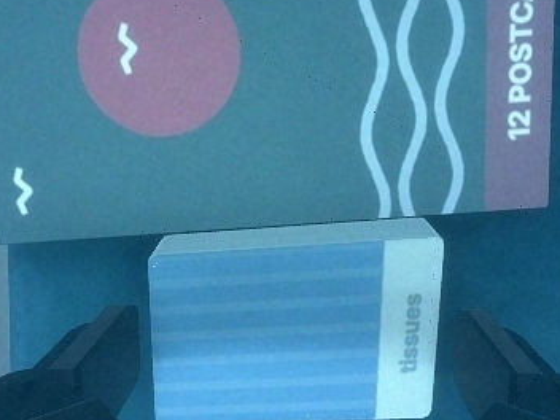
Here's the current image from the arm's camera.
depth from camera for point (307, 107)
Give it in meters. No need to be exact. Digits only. 0.14
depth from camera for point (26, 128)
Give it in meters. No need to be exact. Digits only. 0.14
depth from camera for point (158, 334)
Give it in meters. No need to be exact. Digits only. 0.15
